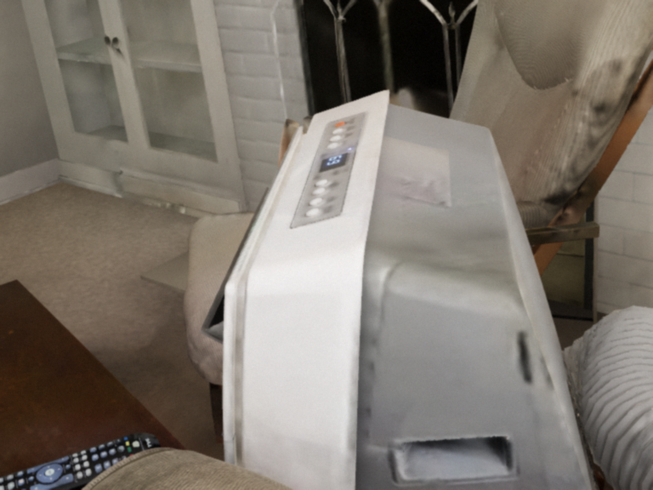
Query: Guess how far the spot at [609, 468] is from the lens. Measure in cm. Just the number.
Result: 87.3
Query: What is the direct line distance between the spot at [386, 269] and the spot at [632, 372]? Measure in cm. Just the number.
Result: 34.7
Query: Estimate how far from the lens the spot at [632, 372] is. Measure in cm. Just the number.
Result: 90.3
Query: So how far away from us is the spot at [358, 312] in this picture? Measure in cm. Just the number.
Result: 69.8
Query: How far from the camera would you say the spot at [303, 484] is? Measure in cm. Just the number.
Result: 78.5
